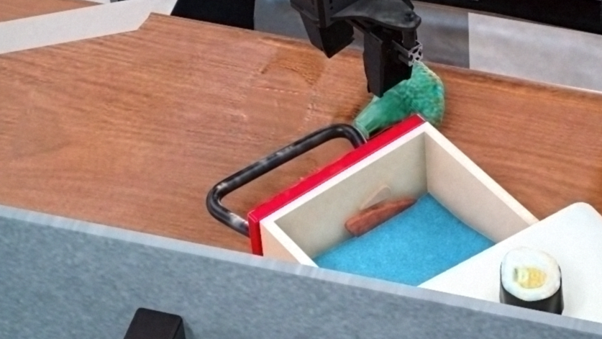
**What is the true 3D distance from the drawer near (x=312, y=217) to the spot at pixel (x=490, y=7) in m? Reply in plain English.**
0.31 metres or so.

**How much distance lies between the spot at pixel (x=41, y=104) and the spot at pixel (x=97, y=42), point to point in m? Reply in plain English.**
The distance is about 0.06 metres.

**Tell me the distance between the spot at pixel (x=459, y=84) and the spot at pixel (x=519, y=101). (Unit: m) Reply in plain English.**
About 0.04 metres, straight-line.

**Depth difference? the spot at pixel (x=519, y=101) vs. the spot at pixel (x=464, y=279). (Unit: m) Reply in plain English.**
Roughly 0.22 metres farther from the camera.

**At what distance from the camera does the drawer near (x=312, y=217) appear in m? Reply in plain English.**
That's 1.35 metres.

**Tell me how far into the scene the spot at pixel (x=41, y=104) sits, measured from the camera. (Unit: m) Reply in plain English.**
That's 1.52 metres.

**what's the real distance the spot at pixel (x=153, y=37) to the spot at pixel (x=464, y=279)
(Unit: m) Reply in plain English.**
Just about 0.35 metres.

